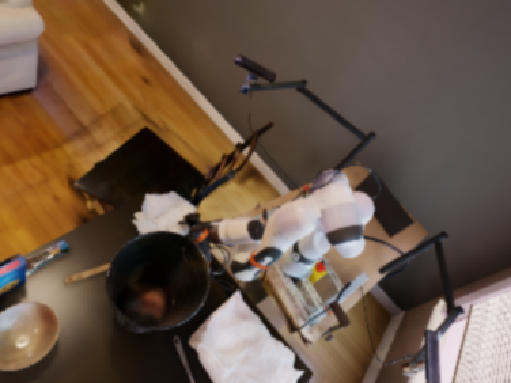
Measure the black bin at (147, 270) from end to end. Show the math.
Actual size ≈ 27.7 cm
Opposite edges: (146, 233), (169, 327)
Size in the image = √((169 - 146)² + (327 - 233)²) = 97 px
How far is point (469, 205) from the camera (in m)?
1.978
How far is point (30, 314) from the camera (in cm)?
98.8
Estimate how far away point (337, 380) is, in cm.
210.0
